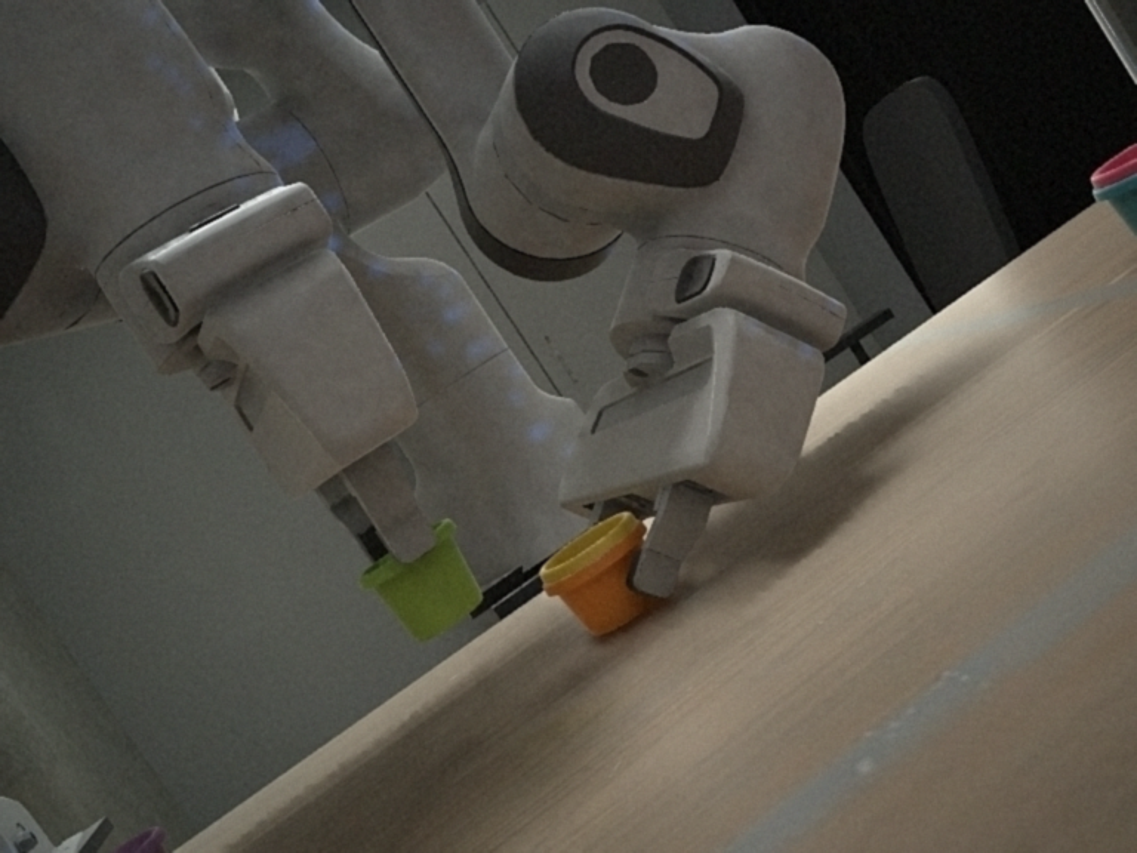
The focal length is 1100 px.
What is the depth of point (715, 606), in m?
0.441
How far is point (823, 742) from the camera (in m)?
0.277
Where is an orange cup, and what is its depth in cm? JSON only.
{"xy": [587, 596], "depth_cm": 49.5}
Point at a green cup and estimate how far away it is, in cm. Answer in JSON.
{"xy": [427, 597], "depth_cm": 46.3}
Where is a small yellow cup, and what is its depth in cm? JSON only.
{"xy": [607, 529], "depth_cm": 53.2}
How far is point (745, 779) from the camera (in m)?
0.285
